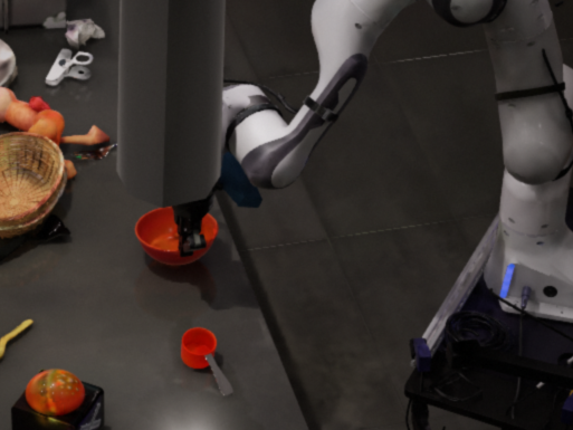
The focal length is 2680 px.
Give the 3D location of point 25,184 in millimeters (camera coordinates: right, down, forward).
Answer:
(-448, -52, 4587)

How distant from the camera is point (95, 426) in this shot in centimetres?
412.0

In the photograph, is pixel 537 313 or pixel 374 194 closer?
pixel 537 313

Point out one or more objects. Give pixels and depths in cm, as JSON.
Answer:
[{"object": "white crumpled paper", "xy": [88, 27], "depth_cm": 490.3}, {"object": "orange plush toy", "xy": [3, 103], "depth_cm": 468.1}]

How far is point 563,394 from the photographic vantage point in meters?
4.36

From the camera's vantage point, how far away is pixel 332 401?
555.3 centimetres

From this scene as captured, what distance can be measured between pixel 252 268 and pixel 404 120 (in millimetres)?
657

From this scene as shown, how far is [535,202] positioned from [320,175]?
1.79 m

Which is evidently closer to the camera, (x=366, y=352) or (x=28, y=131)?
(x=28, y=131)

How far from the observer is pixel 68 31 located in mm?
4884

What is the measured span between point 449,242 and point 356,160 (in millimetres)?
349

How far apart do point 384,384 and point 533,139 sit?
1.46 metres

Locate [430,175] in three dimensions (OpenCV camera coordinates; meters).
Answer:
(0.330, -0.090, 6.146)

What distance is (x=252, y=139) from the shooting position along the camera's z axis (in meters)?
4.13

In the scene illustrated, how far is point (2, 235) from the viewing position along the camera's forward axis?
445.9 cm

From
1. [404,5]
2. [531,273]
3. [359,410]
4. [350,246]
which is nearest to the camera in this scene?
[404,5]

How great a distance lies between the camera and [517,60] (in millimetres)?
4210

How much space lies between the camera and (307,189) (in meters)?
6.09
